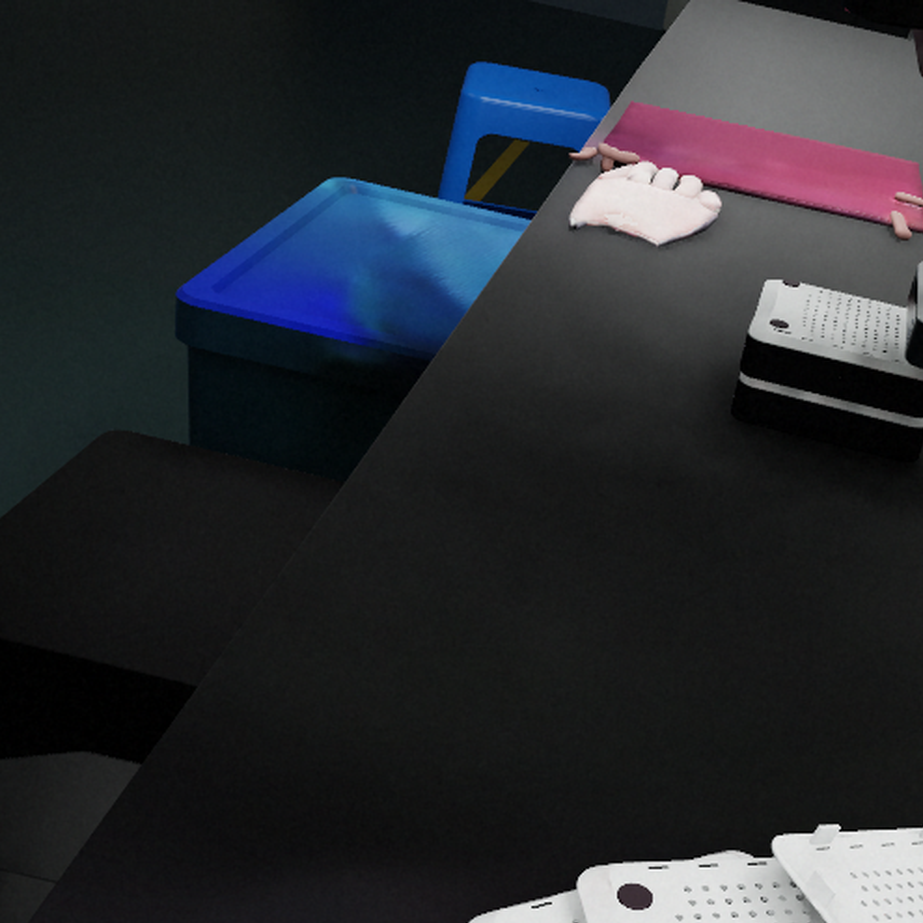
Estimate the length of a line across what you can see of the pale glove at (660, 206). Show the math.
Physical size ≈ 9.7 cm
Edge pixels: (585, 190), (716, 218)
Size in the image = √((716 − 585)² + (218 − 190)²) = 134 px
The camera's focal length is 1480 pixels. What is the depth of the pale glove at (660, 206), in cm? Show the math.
Distance from the camera = focal length × physical size ÷ size in the image = 1480 × 9.7 ÷ 134 = 107.1 cm
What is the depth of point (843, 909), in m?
0.42
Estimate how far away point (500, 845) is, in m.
0.46
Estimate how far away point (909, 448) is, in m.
0.77
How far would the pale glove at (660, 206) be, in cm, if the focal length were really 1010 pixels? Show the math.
Distance from the camera = focal length × physical size ÷ size in the image = 1010 × 9.7 ÷ 134 = 73.1 cm
